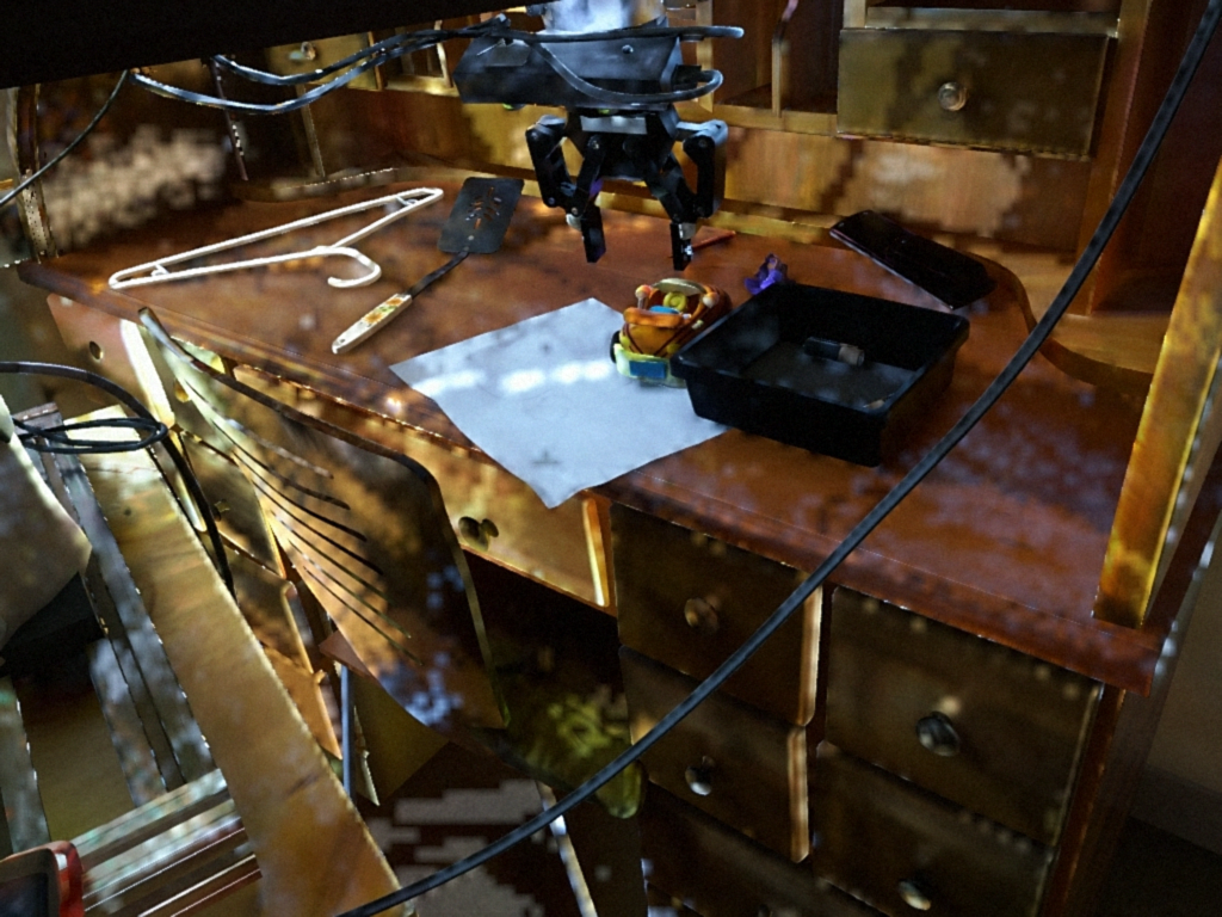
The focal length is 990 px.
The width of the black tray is 0.19m.
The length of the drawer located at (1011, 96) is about 0.21m.
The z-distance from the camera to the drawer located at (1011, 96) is 0.74m.
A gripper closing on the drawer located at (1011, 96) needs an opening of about 0.08m.
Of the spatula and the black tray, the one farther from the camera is the spatula.
